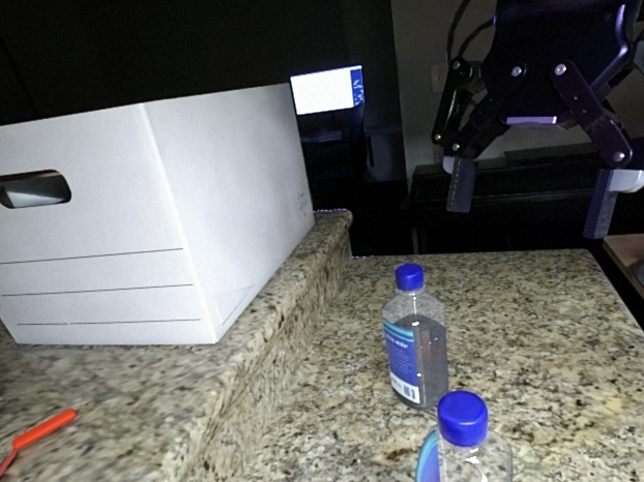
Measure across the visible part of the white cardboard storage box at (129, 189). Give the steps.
Real span ~ 26.3 cm
Edge pixels: (118, 106), (151, 344)
Span in the image = sqrt((151 - 118)**2 + (344 - 106)**2) = 240 px
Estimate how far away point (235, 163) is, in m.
0.50
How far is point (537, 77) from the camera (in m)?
0.23
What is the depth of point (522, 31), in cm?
23.3
